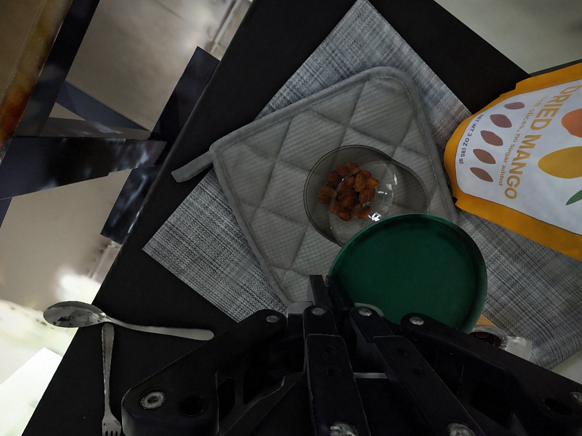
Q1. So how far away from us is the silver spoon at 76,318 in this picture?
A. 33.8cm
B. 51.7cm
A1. A

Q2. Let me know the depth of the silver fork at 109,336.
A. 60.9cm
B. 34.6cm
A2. B

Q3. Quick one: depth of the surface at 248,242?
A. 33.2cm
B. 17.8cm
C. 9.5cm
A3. A

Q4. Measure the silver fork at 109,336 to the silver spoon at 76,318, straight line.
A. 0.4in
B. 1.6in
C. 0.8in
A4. B

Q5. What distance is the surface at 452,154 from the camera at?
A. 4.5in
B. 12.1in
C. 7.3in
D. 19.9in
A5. B

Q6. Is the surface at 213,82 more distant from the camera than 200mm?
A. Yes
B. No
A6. A

